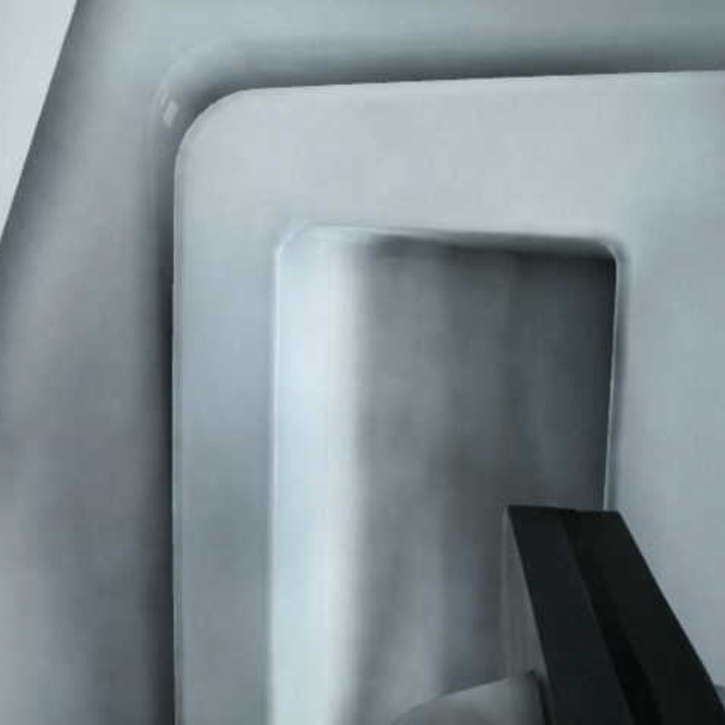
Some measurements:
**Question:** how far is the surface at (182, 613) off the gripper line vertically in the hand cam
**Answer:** Down 1.6 centimeters.

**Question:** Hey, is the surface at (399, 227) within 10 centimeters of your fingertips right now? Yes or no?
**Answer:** Yes.

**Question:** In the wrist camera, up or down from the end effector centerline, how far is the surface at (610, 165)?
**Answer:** Up 4.3 centimeters.

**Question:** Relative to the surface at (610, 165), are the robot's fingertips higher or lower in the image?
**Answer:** Lower.

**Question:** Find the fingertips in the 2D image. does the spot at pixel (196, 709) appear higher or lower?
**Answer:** Lower.

